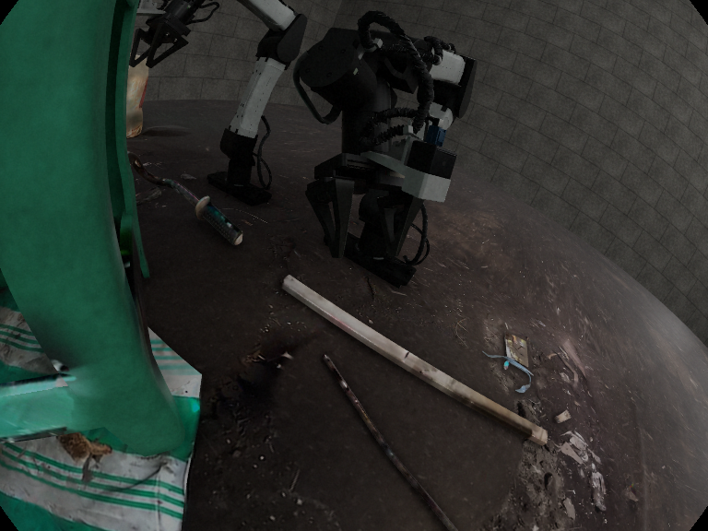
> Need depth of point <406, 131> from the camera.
That's 22.7 centimeters.
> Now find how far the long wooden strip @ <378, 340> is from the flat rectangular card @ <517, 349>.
31.8 centimeters or so.
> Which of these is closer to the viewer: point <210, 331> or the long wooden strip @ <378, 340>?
Point <210, 331>, I think.
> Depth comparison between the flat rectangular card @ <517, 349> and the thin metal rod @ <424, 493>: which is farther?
The flat rectangular card is further.
